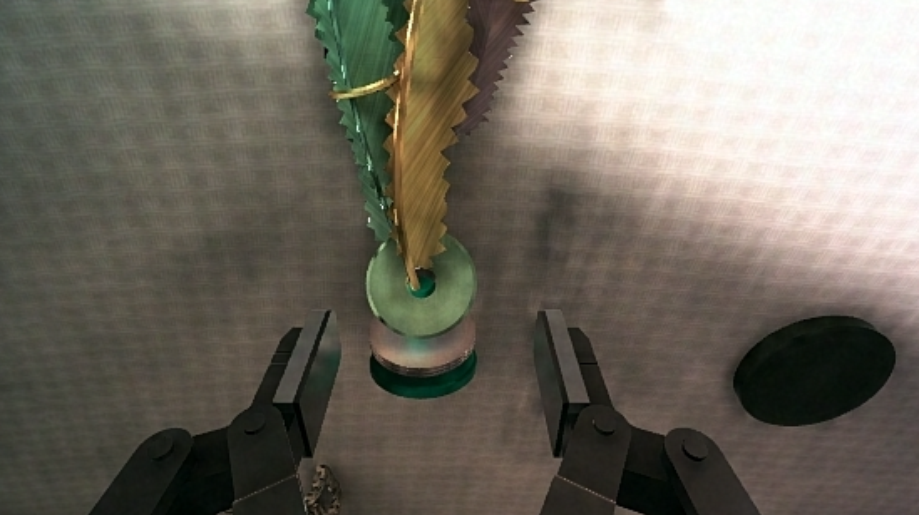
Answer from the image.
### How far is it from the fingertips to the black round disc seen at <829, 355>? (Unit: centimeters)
~15.7 cm

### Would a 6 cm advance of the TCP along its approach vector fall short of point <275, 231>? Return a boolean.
False

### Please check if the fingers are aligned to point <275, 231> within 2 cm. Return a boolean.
False

